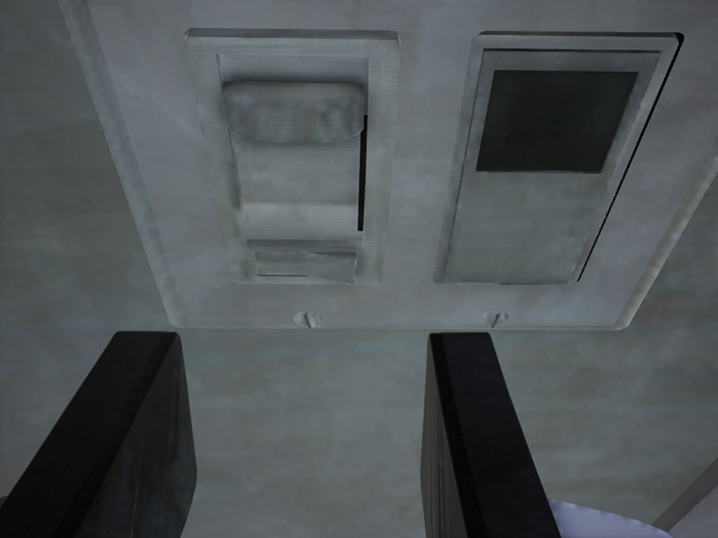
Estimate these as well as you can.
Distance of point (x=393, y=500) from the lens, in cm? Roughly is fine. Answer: 29cm
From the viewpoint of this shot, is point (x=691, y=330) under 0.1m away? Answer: no
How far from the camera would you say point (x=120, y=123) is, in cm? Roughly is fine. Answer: 13cm
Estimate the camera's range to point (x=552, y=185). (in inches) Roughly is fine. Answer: 5in
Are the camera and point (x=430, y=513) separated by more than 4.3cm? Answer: yes
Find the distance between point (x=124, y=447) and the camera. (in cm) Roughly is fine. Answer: 6cm
